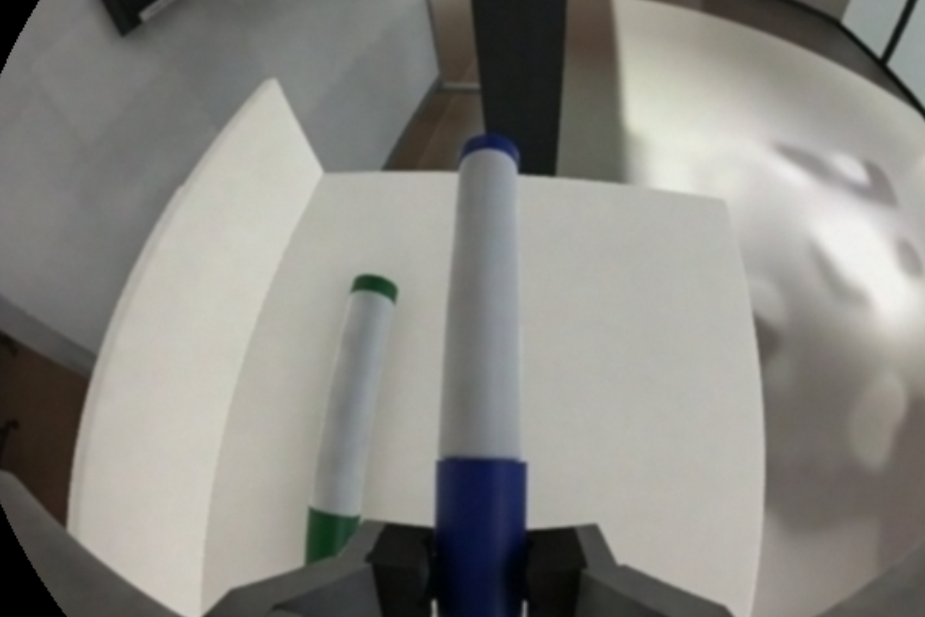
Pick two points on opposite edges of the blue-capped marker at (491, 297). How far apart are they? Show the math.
Actual span ≈ 1.7 cm
Endpoints: (447, 297), (520, 297)
Span in the image = 520 - 447 = 73 px
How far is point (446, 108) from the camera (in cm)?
129.0
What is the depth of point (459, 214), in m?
0.094
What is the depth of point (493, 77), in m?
0.556
